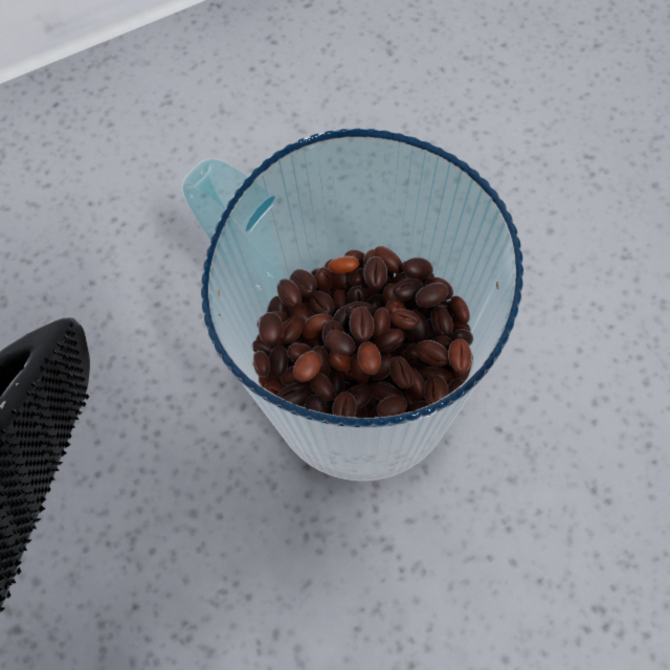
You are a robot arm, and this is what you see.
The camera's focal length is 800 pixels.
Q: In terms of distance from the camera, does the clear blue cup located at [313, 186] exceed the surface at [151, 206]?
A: no
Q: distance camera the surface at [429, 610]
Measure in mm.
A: about 284 mm
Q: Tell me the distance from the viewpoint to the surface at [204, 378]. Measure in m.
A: about 0.317 m
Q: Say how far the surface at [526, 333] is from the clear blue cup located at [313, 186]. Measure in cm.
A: about 12.3 cm
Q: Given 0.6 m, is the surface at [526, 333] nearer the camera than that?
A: yes
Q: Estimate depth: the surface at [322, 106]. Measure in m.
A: about 0.359 m
